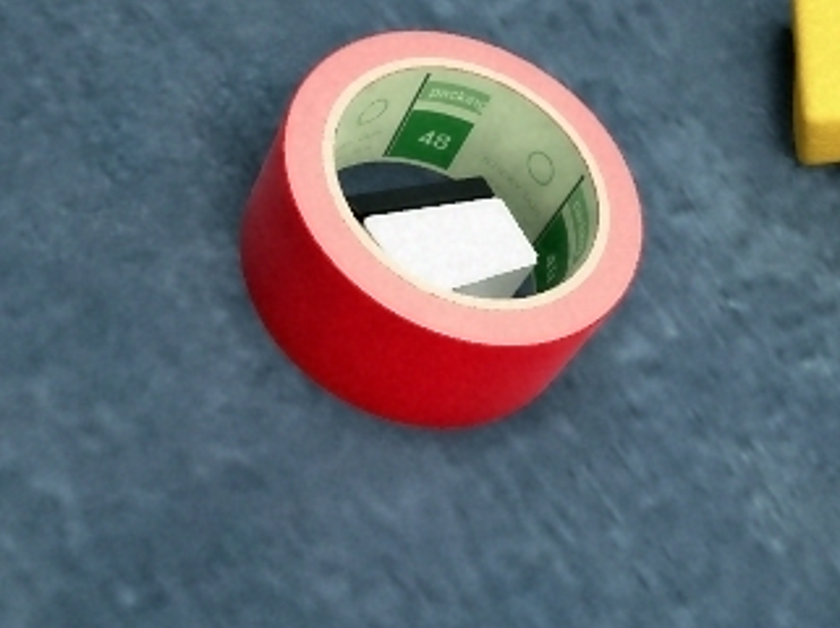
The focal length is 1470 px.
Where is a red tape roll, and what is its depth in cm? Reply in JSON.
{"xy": [417, 357], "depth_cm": 36.4}
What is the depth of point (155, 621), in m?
0.336
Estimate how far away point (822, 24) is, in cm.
51.3
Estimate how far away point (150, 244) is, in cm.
39.3
